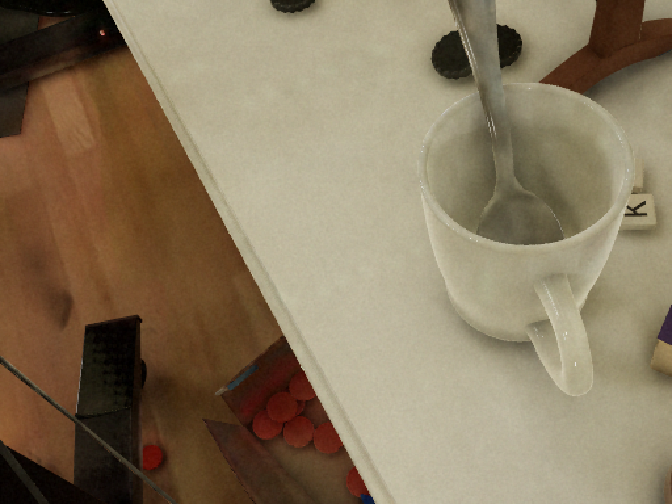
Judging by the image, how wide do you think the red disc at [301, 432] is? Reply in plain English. The red disc at [301, 432] has a width of 3.2 centimeters.
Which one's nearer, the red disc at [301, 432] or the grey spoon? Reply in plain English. Of the two, the red disc at [301, 432] and the grey spoon, the one nearest the camera is the grey spoon.
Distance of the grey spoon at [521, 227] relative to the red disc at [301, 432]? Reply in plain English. The red disc at [301, 432] and the grey spoon at [521, 227] are 51.7 centimeters apart.
